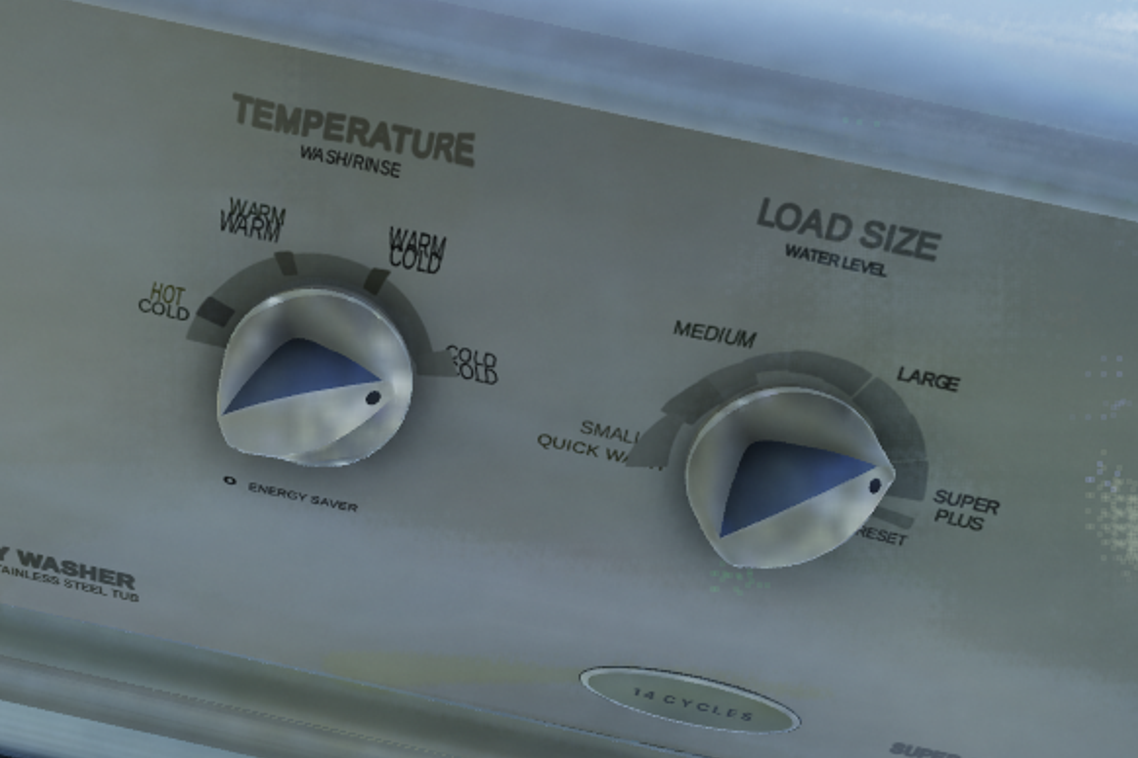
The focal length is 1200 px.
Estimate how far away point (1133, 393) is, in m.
0.235
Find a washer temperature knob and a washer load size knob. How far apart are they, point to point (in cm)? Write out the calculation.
Washer temperature knob: pixel (331, 385), depth ≈ 22.3 cm
Washer load size knob: pixel (781, 489), depth ≈ 22.5 cm
Gap in the image plane ≈ 8.6 cm
Depth gap = 22.5 - 22.3 = 0.2 cm
Straight-line distance = √(gap in the image plane² + depth gap²) = √(8.6² + 0.2²) = 8.6 cm
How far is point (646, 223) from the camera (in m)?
0.234
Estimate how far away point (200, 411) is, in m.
0.252
